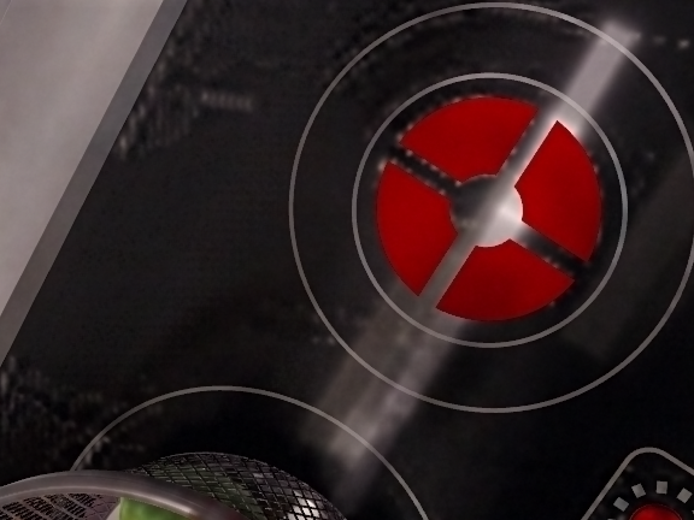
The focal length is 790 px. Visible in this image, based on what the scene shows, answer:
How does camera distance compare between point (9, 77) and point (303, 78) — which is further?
point (9, 77)

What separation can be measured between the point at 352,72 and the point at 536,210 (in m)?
0.052

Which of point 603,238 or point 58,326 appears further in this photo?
point 58,326

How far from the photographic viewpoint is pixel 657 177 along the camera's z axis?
0.166 metres

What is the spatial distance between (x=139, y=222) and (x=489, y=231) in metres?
0.086

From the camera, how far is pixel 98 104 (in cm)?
20.2

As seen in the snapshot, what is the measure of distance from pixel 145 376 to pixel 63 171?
0.056 m

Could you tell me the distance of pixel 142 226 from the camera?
0.648ft

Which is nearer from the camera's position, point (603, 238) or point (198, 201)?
point (603, 238)

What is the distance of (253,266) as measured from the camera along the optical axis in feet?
0.627

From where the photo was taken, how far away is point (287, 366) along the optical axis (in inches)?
7.53

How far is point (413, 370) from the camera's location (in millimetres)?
183

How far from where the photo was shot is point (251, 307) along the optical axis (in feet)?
0.631

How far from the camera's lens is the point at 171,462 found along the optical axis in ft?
0.558

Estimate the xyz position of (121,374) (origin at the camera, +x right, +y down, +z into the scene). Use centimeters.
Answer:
(-5.7, 2.9, 20.3)

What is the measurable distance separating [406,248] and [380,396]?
3.5 centimetres

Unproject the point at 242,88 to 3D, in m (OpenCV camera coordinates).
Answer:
(-0.024, -0.040, 0.188)

